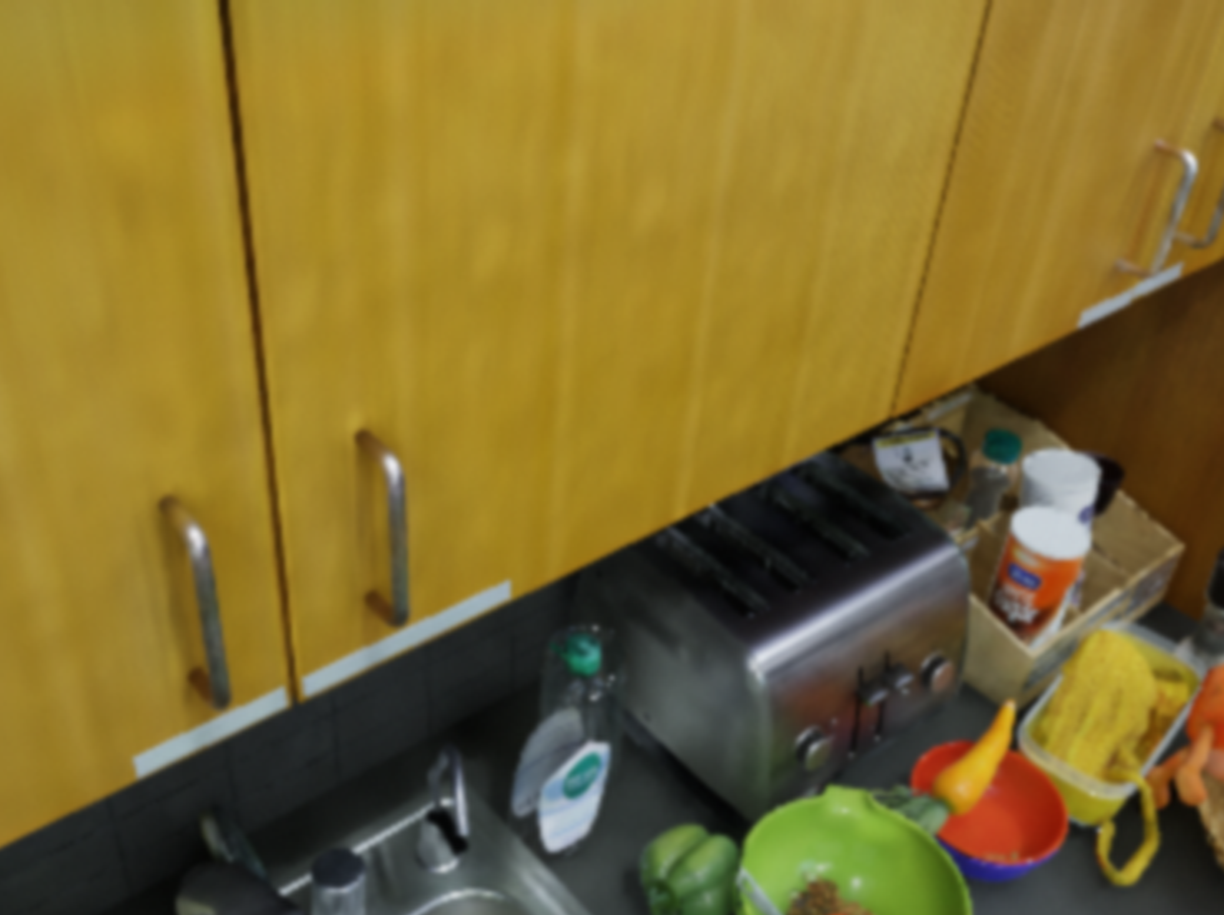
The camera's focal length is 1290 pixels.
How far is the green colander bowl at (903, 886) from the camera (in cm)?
102.2
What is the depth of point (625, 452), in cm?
71.5
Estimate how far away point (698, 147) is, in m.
0.632
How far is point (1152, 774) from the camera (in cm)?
119.2
